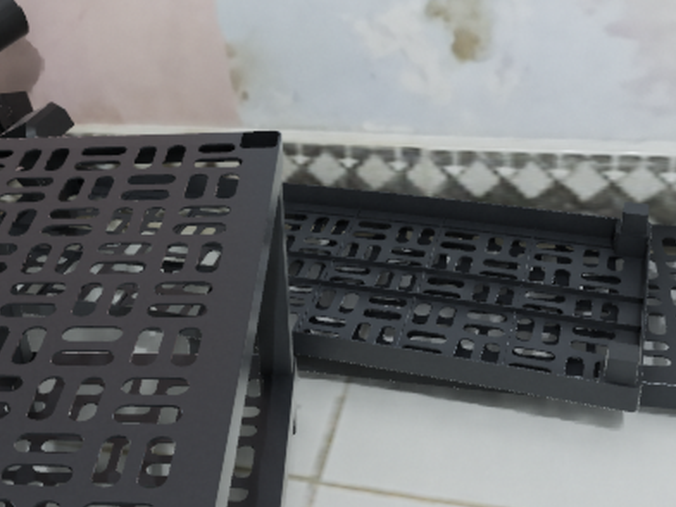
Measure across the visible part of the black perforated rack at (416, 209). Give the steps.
Physical size ≈ 24.7 cm
Opposite edges: (312, 289), (646, 308)
Size in the image = √((646 − 312)² + (308 − 289)²) = 335 px
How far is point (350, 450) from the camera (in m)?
0.719
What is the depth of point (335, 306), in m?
0.794
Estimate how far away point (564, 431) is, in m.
0.714
